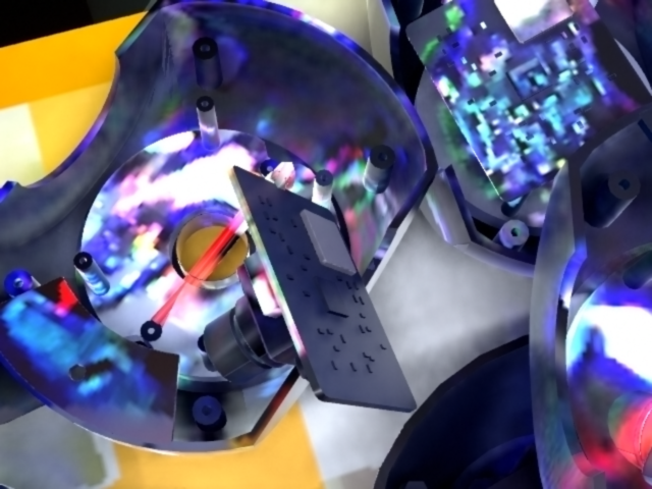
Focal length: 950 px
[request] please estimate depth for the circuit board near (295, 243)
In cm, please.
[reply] 19.3 cm.
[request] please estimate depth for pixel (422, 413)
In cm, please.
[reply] 19.3 cm.
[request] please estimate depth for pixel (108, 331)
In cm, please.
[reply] 19.5 cm.
